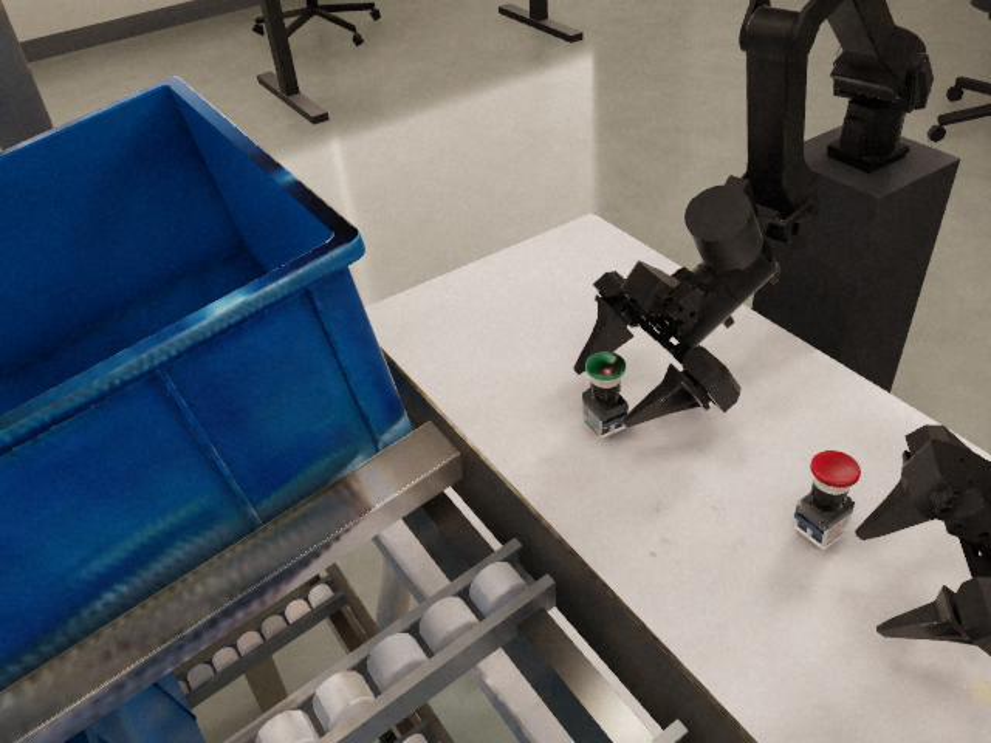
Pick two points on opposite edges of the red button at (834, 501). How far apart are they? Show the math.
True span ≈ 4.0 cm
Opposite edges: (810, 493), (853, 507)
Span in pixels = sqrt((853 - 810)^2 + (507 - 493)^2) = 45 px
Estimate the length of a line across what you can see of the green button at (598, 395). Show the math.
True span ≈ 3.9 cm
Opposite edges: (582, 395), (620, 395)
Span in pixels = 620 - 582 = 38 px
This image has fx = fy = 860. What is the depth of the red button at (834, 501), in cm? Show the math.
Depth = focal length * true span / span in pixels = 860 * 4.0 / 45 = 76.4 cm
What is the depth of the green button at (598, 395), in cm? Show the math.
Depth = focal length * true span / span in pixels = 860 * 3.9 / 38 = 88.3 cm
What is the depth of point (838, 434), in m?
0.845
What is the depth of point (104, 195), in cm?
76.1
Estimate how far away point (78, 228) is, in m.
0.762
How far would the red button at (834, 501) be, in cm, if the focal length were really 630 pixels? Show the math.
Depth = focal length * true span / span in pixels = 630 * 4.0 / 45 = 56.0 cm
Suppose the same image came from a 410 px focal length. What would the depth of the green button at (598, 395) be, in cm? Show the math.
Depth = focal length * true span / span in pixels = 410 * 3.9 / 38 = 42.1 cm
